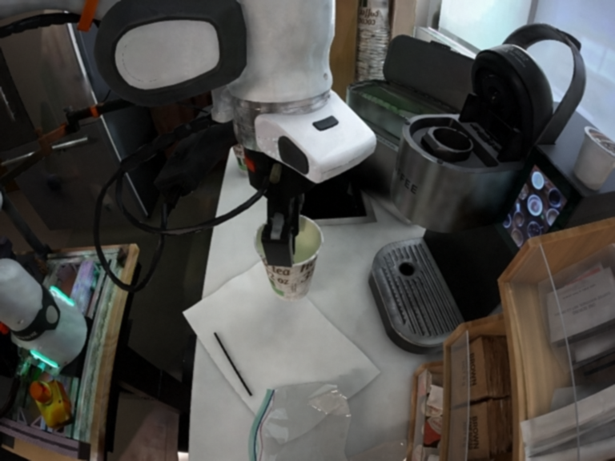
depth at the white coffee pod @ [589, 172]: 19.7 cm
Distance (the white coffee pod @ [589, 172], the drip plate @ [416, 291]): 32.4 cm
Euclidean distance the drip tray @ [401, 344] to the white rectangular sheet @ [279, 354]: 18.6 cm
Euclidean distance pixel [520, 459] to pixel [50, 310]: 67.8 cm
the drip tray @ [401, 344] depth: 43.3 cm
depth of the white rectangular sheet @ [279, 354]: 44.2 cm
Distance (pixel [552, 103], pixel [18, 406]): 103.6 cm
